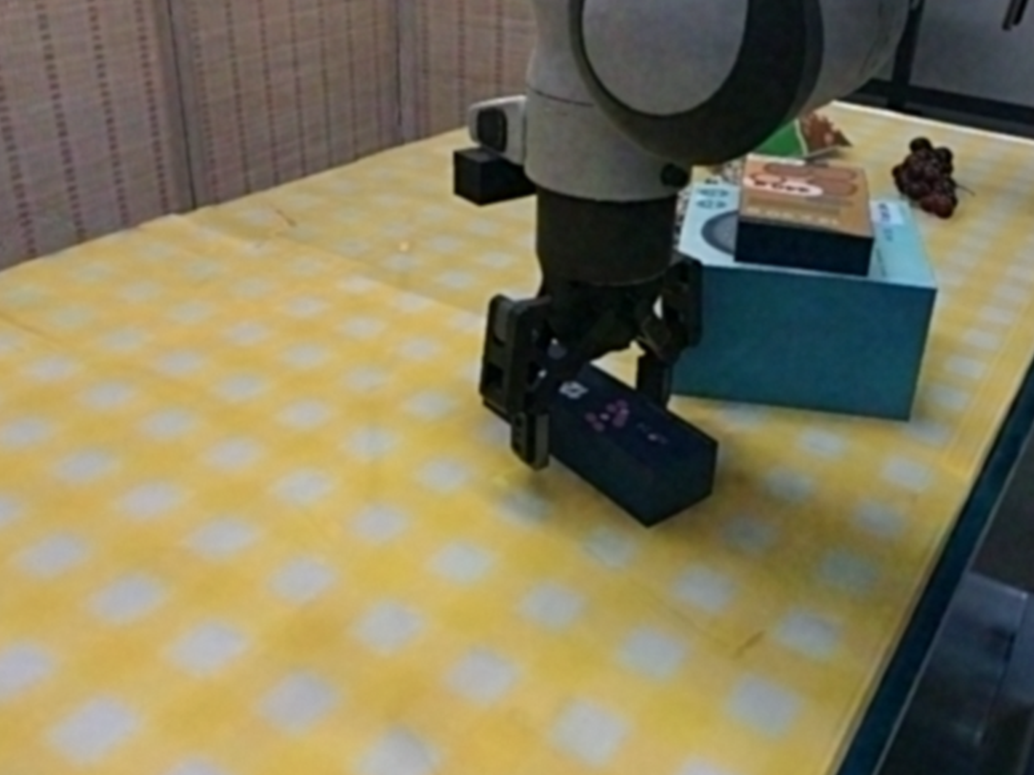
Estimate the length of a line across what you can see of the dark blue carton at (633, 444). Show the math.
Actual span ≈ 6.2 cm
Edges: (601, 492), (661, 403)
Span in pixels = sqrt((661 - 601)^2 + (492 - 403)^2) = 107 px
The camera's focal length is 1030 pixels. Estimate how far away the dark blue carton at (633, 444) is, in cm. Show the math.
Distance from the camera = focal length * actual span / span in pixels = 1030 * 6.2 / 107 = 59.7 cm
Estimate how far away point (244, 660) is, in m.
0.451
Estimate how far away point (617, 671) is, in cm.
46.2
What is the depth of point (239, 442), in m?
0.599
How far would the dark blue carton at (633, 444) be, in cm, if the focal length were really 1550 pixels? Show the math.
Distance from the camera = focal length * actual span / span in pixels = 1550 * 6.2 / 107 = 89.8 cm
